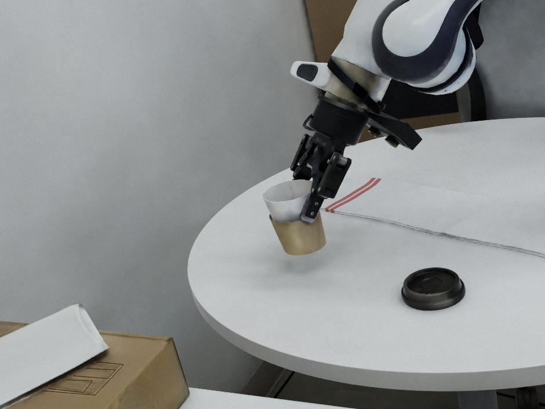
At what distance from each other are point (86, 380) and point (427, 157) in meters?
0.871

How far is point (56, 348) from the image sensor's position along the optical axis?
747 mm

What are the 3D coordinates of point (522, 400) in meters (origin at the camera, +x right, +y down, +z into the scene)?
(0.618, 0.483, 1.658)

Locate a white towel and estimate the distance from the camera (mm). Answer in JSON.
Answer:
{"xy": [490, 225], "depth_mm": 997}

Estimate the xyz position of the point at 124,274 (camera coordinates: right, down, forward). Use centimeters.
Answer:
(-31.6, 14.9, 142.9)

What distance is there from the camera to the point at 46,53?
1.247 meters

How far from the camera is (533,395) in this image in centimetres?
165.5

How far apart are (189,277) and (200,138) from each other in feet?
2.267

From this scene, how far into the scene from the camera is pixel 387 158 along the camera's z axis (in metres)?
1.403

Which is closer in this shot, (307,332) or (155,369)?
(155,369)

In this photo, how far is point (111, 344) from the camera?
767 millimetres

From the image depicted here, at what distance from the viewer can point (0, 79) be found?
1.153 metres

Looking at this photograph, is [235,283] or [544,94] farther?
[544,94]

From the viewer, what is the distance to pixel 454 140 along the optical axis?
141.4 centimetres

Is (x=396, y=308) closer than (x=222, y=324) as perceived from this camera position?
Yes

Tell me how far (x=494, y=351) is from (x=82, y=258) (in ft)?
2.794

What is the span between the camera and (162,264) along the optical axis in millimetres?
1545

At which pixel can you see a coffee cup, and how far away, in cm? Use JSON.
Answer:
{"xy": [305, 242], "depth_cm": 94.6}

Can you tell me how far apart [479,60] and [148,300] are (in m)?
0.919
